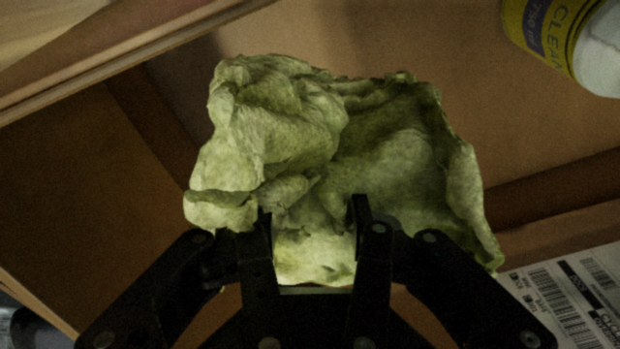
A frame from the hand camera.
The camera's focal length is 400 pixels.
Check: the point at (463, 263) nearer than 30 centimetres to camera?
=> yes
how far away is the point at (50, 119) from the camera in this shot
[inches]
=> ~9.4 inches
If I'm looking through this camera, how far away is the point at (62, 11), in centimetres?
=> ~36.0 centimetres
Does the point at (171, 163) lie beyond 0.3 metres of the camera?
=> yes
